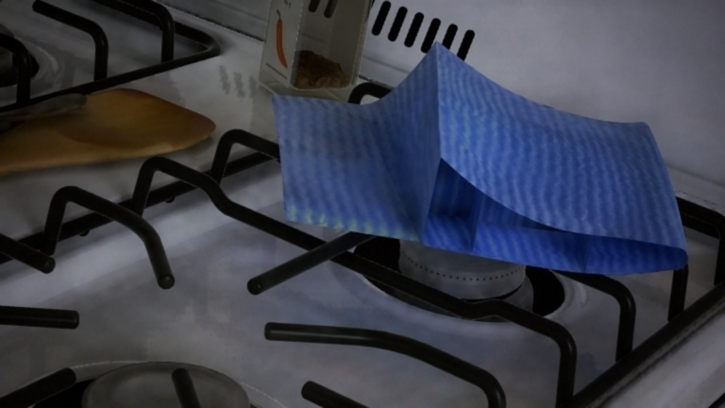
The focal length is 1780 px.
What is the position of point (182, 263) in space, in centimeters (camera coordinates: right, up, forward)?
(-8.1, -2.7, 79.8)

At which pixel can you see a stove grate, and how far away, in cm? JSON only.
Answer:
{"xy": [190, 178], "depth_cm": 76.0}

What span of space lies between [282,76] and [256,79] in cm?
3.5

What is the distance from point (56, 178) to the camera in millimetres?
798

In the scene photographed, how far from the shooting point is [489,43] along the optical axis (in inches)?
38.03

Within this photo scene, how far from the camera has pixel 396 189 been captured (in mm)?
776

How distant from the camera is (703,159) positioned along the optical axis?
2.977 feet

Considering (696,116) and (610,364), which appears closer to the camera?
(610,364)

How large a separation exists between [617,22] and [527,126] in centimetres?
17.2

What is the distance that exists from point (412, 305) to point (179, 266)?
10.5 centimetres

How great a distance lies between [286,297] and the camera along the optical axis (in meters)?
0.79

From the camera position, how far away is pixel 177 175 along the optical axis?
76.3cm

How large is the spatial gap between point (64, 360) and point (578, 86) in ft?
1.17

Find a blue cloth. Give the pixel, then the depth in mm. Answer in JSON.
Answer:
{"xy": [463, 184], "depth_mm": 758}

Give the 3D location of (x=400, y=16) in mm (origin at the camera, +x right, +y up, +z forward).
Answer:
(21, 105, 991)

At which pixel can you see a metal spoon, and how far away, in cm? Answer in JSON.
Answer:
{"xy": [72, 100], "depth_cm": 85.3}

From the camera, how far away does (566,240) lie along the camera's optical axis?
2.486ft

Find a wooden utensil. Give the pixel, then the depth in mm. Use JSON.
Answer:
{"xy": [85, 127], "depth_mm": 846}

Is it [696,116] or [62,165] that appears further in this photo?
[696,116]

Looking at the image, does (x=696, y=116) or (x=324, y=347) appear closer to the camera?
(x=324, y=347)

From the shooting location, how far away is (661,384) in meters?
0.71
